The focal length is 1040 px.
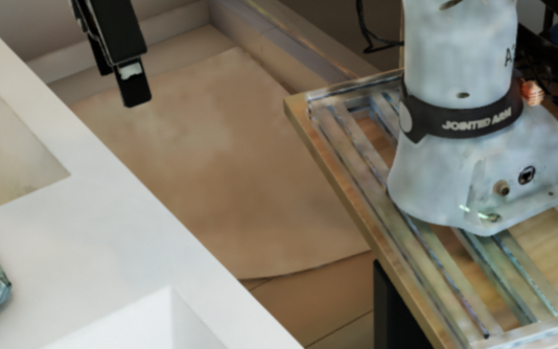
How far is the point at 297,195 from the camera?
93.34 inches

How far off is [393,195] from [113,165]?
1.018ft

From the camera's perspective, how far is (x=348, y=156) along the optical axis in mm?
1234

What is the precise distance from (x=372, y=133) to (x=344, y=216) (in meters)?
0.990

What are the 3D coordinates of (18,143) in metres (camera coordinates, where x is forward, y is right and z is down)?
(1.118, -0.277, -0.033)

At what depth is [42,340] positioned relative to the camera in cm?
86.0

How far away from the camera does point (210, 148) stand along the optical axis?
2526 mm

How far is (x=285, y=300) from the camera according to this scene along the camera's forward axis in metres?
2.123

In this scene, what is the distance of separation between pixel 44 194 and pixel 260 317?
0.272 m

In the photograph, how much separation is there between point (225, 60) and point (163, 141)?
38.8 cm

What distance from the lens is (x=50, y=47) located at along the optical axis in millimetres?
2762

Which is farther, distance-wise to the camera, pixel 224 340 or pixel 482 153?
pixel 482 153

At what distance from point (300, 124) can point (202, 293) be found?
1.626ft

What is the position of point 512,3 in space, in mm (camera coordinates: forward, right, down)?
(1022, 228, -167)

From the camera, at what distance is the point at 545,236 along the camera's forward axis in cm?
115.7

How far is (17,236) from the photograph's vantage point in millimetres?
963

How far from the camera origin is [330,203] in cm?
234.5

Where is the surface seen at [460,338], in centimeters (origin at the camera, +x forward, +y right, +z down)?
(101.6, 17.7, 16.0)

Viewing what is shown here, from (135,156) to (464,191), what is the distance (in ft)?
5.033
